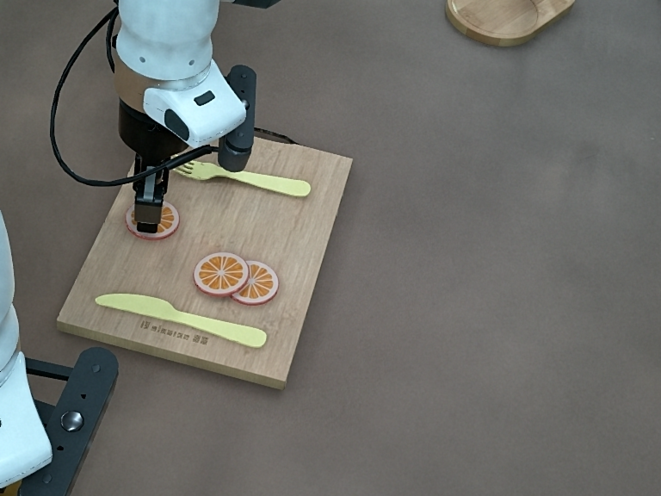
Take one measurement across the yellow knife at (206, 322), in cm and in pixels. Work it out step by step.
True span ≈ 16.9 cm
Edges: (105, 294), (265, 339)
Apparent span = √((265 − 105)² + (339 − 294)²) = 166 px
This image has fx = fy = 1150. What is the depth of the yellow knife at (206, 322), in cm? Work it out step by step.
Depth = focal length × true span ÷ apparent span = 1150 × 16.9 ÷ 166 = 117.1 cm
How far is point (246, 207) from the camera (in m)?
1.27
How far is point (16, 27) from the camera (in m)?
1.44
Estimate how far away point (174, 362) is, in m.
1.15
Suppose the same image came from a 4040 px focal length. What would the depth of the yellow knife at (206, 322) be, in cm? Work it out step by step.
Depth = focal length × true span ÷ apparent span = 4040 × 16.9 ÷ 166 = 411.3 cm
